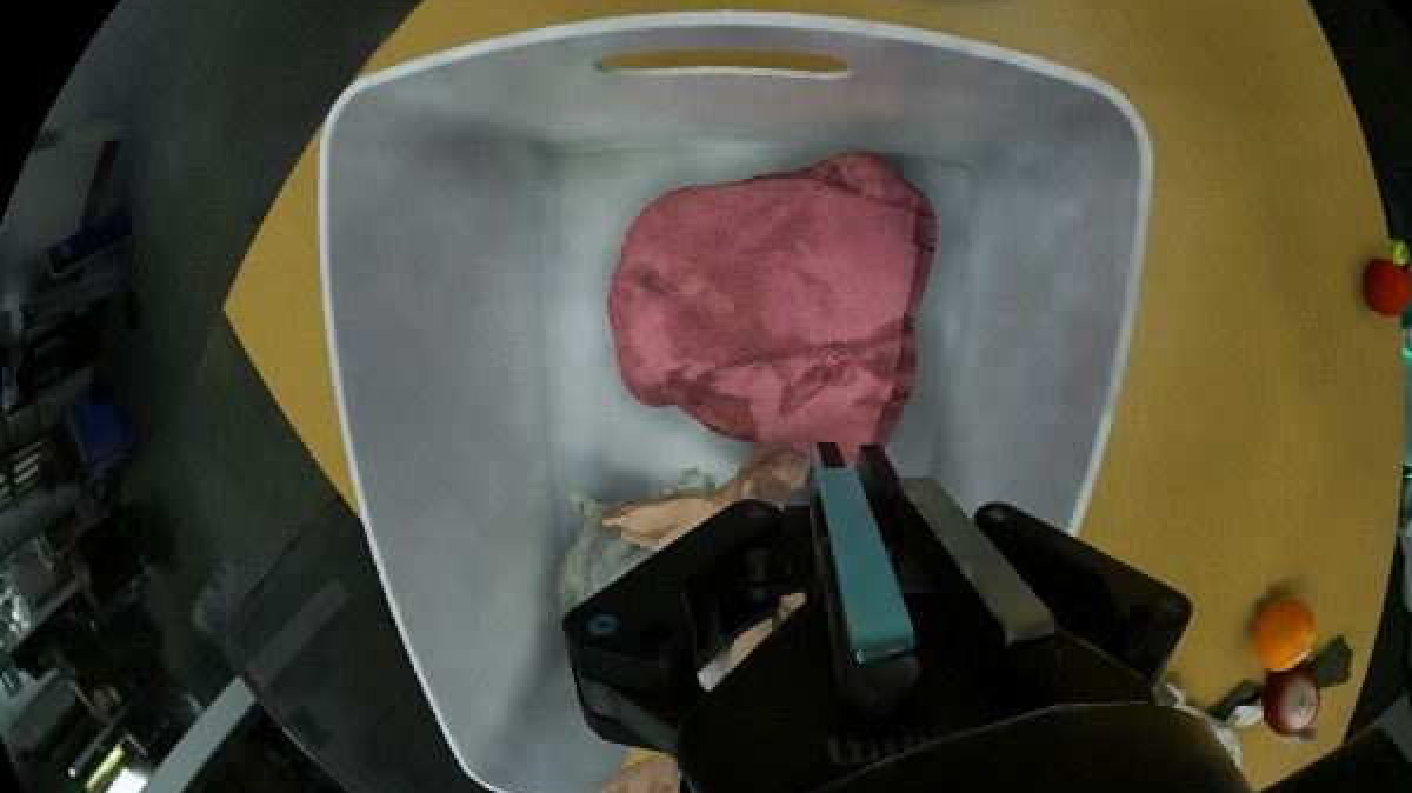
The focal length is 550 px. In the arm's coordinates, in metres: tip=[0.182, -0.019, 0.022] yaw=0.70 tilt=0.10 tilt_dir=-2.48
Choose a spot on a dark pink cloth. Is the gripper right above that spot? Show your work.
Dark pink cloth: at (791, 295)
Where the gripper would land: (833, 393)
Offset right in the picture ≈ -0.022 m
Offset up in the picture ≈ 0.044 m
Picture right, in the arm's axes = (cos(yaw), sin(yaw)) = (cos(0.70), sin(0.70)) = (0.765, 0.644)
Picture up, in the arm's axes = (-sin(yaw), cos(yaw)) = (-0.644, 0.765)
Move = offset right · picture right + offset up · picture up = -0.022 · (0.765, 0.644) + 0.044 · (-0.644, 0.765) = (-0.045, 0.019) m
Target = tip + move = (0.182, -0.019) + (-0.045, 0.019) = (0.137, 0.000) m
Distance to move = √((-0.045)² + 0.019²) = 0.049 m
Lined up (within 0.02 m)? 0.049 ≥ 0.02, so no
